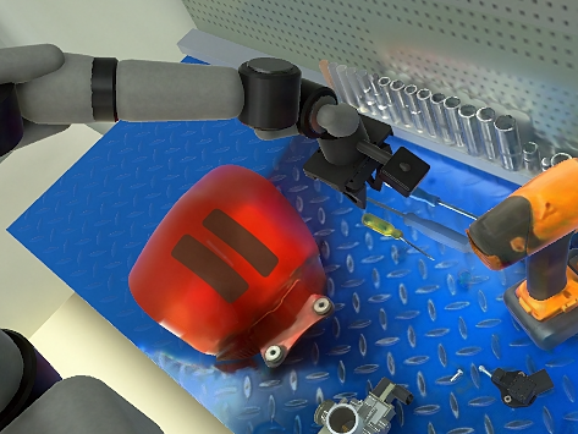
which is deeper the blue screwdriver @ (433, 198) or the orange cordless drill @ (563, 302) The blue screwdriver.
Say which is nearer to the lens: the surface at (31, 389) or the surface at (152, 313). The surface at (31, 389).
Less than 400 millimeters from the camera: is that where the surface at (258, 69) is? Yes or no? No.
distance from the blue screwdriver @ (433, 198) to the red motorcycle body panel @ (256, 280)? Approximately 281 millimeters.
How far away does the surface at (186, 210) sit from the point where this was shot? Approximately 891 millimeters.
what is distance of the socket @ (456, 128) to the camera Approximately 958 millimeters.
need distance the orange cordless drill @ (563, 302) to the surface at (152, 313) Approximately 483 millimeters.
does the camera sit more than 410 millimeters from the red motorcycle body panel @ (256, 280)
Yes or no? Yes.
